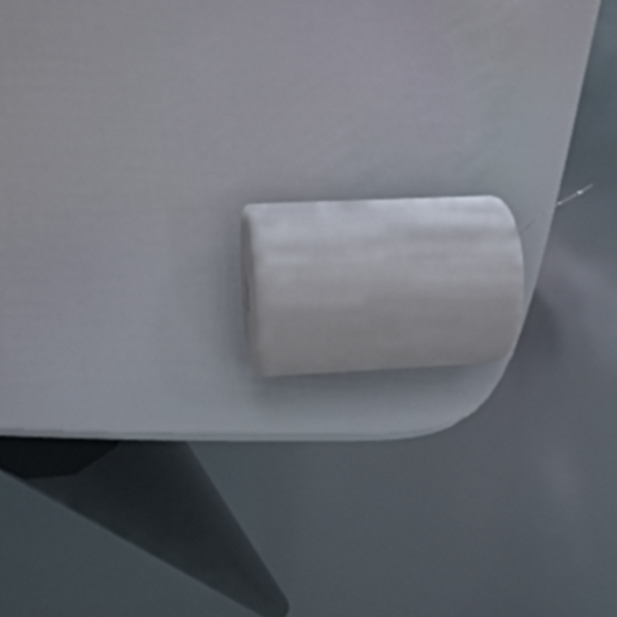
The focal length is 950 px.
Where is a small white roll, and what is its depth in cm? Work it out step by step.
Location: (423, 270)
Edges: (414, 198), (423, 366)
Size in the image = √((423 - 414)² + (366 - 198)²) = 168 px
Physical size ≈ 3.9 cm
Distance = focal length × physical size / size in the image = 950 × 3.9 / 168 = 22.1 cm
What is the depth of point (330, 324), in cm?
21.0
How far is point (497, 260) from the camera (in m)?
0.213
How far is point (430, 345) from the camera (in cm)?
21.8
